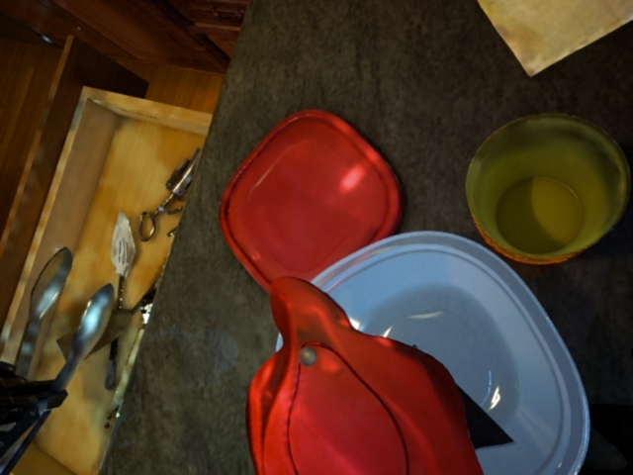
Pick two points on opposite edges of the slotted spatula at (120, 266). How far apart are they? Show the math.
Real span ≈ 14.4 cm
Opposite edges: (116, 309), (126, 217)
Span in pixels = √((126 − 116)² + (309 − 217)²) = 93 px
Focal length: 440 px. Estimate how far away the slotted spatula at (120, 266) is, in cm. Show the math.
Distance from the camera = focal length × real span ÷ span in pixels = 440 × 14.4 ÷ 93 = 68.1 cm
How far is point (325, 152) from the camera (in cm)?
40.4
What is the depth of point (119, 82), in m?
0.744
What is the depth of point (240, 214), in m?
0.431
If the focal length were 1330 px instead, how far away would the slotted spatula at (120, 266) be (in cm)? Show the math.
Distance from the camera = focal length × real span ÷ span in pixels = 1330 × 14.4 ÷ 93 = 205.9 cm
